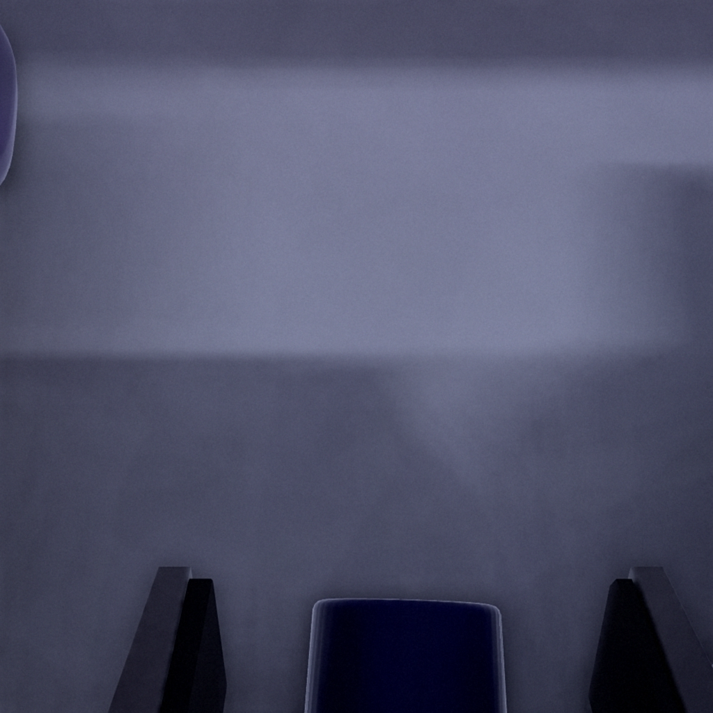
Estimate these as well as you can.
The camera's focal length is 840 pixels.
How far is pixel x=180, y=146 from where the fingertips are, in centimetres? 10.9 cm from the fingertips.
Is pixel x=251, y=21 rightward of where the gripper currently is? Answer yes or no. No.
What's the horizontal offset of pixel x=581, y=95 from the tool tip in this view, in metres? Best guess: 0.040 m to the right.
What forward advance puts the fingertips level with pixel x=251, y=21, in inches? Something like 4.6 in.
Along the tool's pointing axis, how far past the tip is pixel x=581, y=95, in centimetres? Approximately 10.3 cm.
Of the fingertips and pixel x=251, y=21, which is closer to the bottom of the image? The fingertips are closer to the bottom edge than pixel x=251, y=21.
